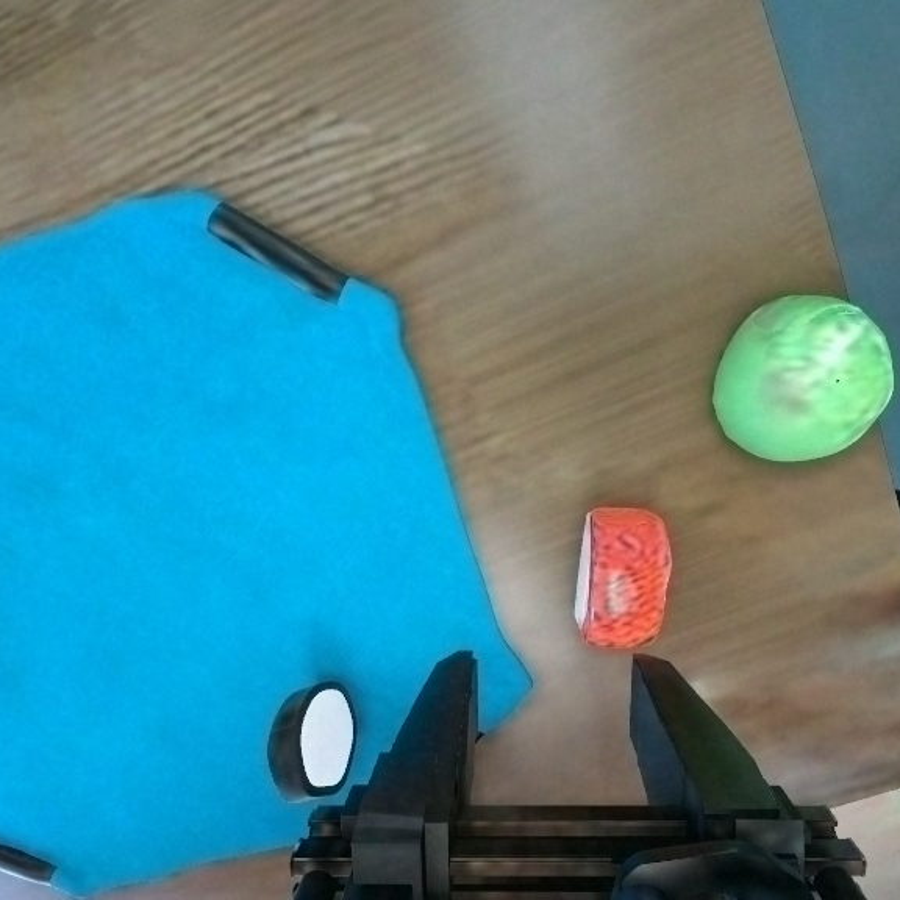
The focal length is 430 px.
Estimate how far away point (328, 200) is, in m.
0.16
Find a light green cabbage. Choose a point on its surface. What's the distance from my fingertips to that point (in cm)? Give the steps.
Where the fingertips would meet: pixel (550, 690), depth ≈ 12.2 cm
Light green cabbage: pixel (807, 369), depth ≈ 14.5 cm
Ahead = object depth - fingertip depth = 14.5 - 12.2 = 2.3 cm
Right of the fingertips ≈ 9.0 cm
Down from the fingertips ≈ -9.6 cm
Total distance = √(ahead² + right² + down²) = √(2.3² + 9.0² + (-9.6)²) = 13.4 cm
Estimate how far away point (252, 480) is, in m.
0.18
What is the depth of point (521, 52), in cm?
15.4
